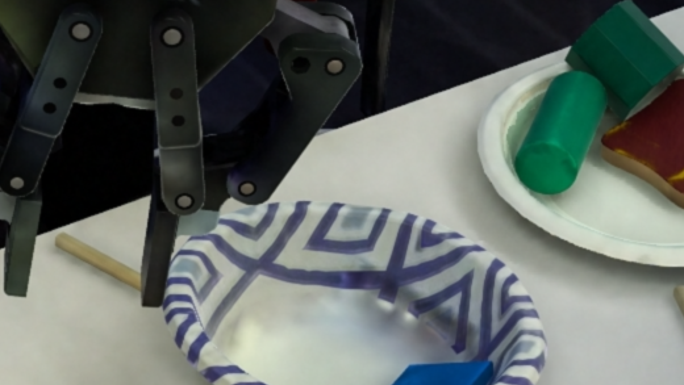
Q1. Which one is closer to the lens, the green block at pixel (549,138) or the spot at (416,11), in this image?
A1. green block at pixel (549,138)

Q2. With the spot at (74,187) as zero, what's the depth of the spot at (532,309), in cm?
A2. -23.4

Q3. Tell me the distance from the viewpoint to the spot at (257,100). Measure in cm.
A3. 239.5

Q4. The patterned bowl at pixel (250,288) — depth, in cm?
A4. 100.0

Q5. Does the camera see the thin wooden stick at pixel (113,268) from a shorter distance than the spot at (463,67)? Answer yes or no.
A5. Yes

